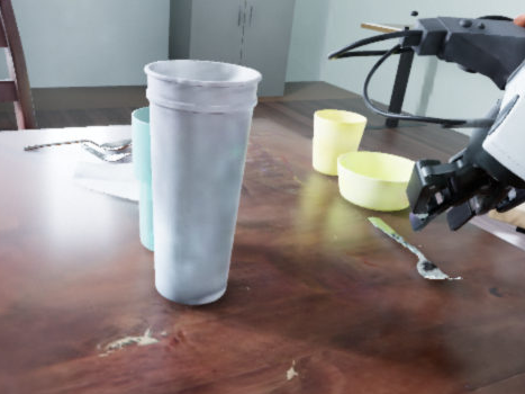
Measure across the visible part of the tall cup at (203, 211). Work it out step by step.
Real size ≈ 21.2 cm
Opposite edges: (203, 60), (203, 303)
Apparent size = 303 - 60 = 243 px
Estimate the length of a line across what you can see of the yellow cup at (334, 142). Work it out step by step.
Real size ≈ 6.7 cm
Opposite edges: (313, 142), (359, 143)
Apparent size = √((359 - 313)² + (143 - 142)²) = 46 px
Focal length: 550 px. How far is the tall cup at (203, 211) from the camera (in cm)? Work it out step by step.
Depth = focal length × real size / apparent size = 550 × 21.2 / 243 = 48.0 cm
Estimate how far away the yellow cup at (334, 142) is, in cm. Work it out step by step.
Depth = focal length × real size / apparent size = 550 × 6.7 / 46 = 80.1 cm
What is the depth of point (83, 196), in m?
0.697
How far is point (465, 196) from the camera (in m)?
0.494
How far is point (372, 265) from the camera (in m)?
0.588
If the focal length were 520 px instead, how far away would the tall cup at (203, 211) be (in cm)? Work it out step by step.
Depth = focal length × real size / apparent size = 520 × 21.2 / 243 = 45.4 cm
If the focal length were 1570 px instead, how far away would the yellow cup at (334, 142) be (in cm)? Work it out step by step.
Depth = focal length × real size / apparent size = 1570 × 6.7 / 46 = 228.7 cm
